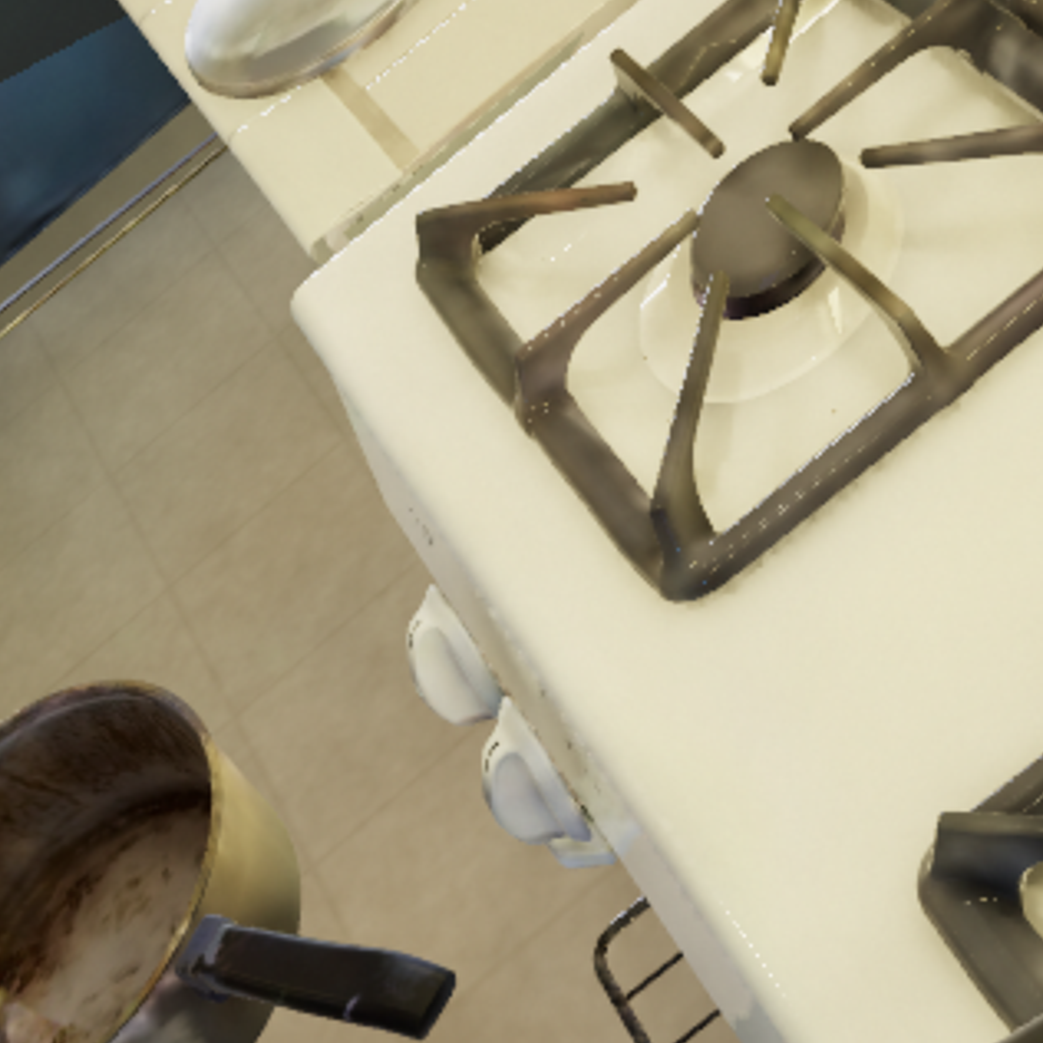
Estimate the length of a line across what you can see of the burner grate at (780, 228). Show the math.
Real size ≈ 22.9 cm
Edges: (530, 438), (1024, 26)
Apparent size = √((1024 - 530)² + (438 - 26)²) = 643 px
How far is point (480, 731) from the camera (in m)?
2.229
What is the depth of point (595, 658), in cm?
85.3
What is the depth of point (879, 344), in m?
0.906
